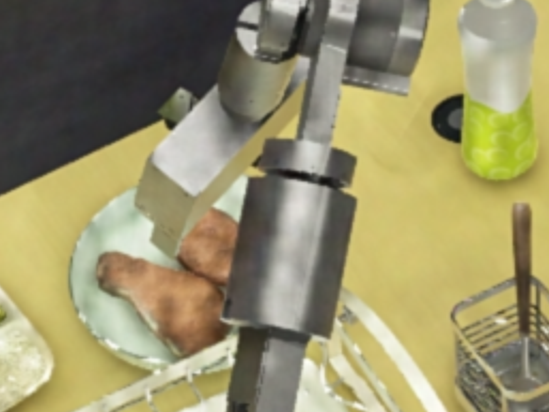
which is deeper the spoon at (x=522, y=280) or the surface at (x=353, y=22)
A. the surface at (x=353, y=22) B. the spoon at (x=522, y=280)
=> B.
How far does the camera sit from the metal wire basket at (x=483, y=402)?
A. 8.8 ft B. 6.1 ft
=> B.
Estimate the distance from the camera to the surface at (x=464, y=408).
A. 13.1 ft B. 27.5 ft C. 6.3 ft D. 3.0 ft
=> C.
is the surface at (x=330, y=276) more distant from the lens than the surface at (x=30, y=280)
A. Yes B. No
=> B.
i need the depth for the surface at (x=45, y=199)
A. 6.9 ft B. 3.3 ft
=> A.
